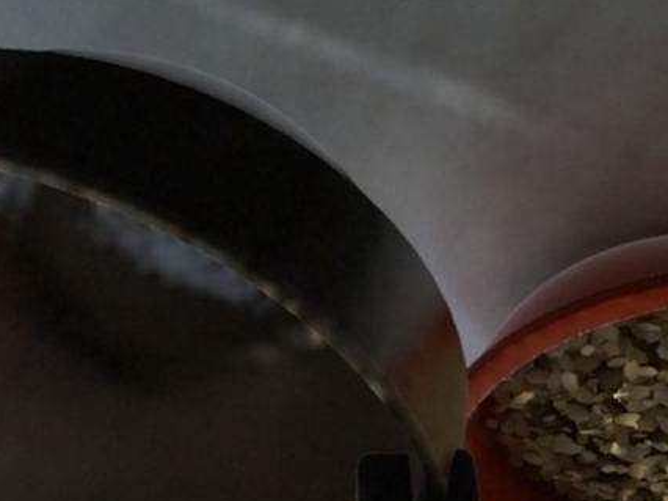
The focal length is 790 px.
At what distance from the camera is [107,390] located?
177 mm

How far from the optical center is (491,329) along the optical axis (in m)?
0.21

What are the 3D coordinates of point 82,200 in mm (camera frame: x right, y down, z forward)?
(-50, -10, 157)

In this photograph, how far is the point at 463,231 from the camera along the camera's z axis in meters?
0.19

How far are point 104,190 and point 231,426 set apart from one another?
10.8cm

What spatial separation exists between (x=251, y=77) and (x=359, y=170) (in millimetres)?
32

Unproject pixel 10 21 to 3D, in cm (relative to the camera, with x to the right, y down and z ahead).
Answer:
(-6.7, -4.7, 16.7)

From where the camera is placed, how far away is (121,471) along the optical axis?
17.1cm

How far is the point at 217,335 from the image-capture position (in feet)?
0.57

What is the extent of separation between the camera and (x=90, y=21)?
0.16 meters

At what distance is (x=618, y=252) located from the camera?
162 mm

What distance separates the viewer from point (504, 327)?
17.0cm
